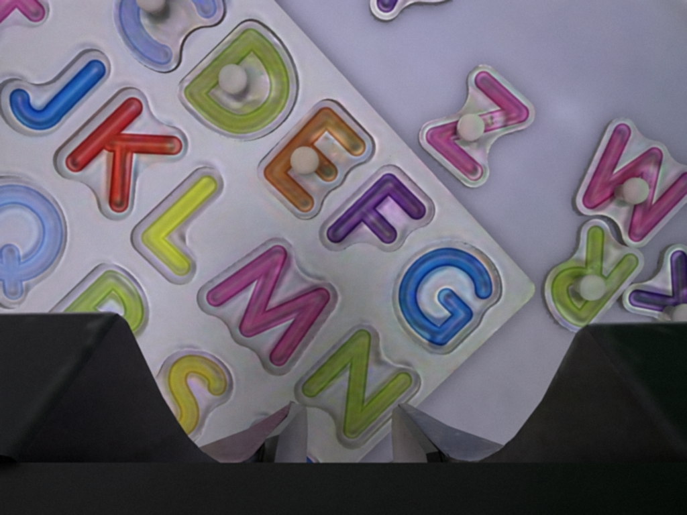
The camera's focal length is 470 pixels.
> What distance is point column 682, row 42 from the camera at? Roughly is fine. Use a full sentence.
Seen from the camera, point column 682, row 42 lies at a depth of 21 cm.
> How far off is point column 349, row 308 from whoever took this picture? Roughly is fine. Use a full sentence.
The distance from the camera to point column 349, row 308 is 20 cm.
> What distance is there between point column 569, row 261 and point column 639, row 195? Roughly is fine. Use a full sentence.
The actual distance between point column 569, row 261 and point column 639, row 195 is close to 4 cm.
> Say the depth of point column 414, row 445. Roughly is fine. Use a full sentence.
Point column 414, row 445 sits 9 cm from the camera.
> Range to point column 157, row 129? Roughly is fine. Use a full sentence.
Point column 157, row 129 has a depth from the camera of 19 cm.
